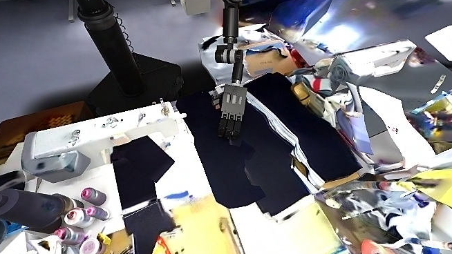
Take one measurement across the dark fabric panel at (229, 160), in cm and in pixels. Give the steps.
Real size ~ 65.7 cm
Opposite edges: (199, 91), (248, 205)
Size in pixels = sqrt((248 - 199)**2 + (205 - 91)**2) = 124 px
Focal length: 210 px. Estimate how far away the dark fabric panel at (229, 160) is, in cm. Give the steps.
Distance from the camera = focal length * real size / size in pixels = 210 * 65.7 / 124 = 111.3 cm
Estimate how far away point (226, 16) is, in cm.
99.1
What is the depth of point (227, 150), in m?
1.043
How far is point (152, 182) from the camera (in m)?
0.944
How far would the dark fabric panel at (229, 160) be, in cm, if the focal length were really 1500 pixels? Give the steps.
Distance from the camera = focal length * real size / size in pixels = 1500 * 65.7 / 124 = 794.8 cm
